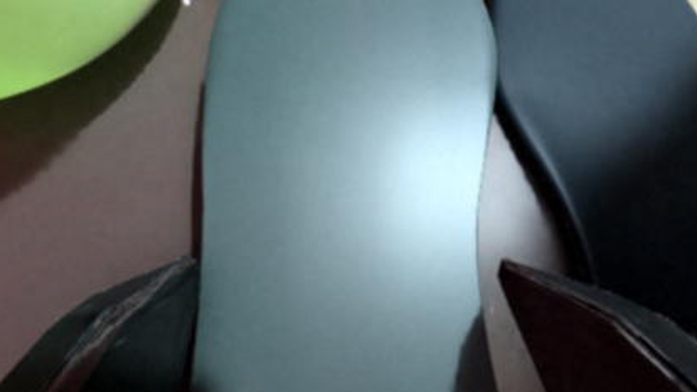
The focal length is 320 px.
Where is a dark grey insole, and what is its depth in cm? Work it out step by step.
Pixel: (398, 150)
Edges: (202, 180), (481, 180)
Span in pixels = 481 - 202 = 279 px
Real span ≈ 7.3 cm
Depth = focal length · real span / span in pixels = 320 · 7.3 / 279 = 8.4 cm
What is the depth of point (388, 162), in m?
0.085
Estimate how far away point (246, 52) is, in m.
0.096
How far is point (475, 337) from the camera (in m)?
0.071
